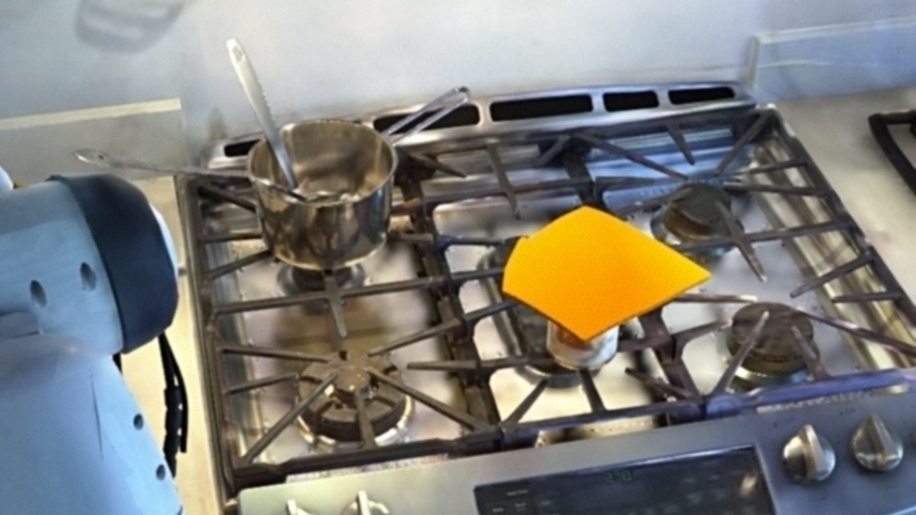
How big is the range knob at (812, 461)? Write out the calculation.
Physical size ≈ 5.2 cm
Edges: (789, 439), (827, 476)
Apparent size = √((827 - 789)² + (476 - 439)²) = 53 px
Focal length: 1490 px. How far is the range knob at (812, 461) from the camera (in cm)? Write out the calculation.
Depth = focal length × physical size / apparent size = 1490 × 5.2 / 53 = 146.2 cm
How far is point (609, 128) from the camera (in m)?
1.906
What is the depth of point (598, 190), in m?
1.825
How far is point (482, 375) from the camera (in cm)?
158.1
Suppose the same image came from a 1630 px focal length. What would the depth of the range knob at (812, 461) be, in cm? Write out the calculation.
Depth = focal length × physical size / apparent size = 1630 × 5.2 / 53 = 159.9 cm
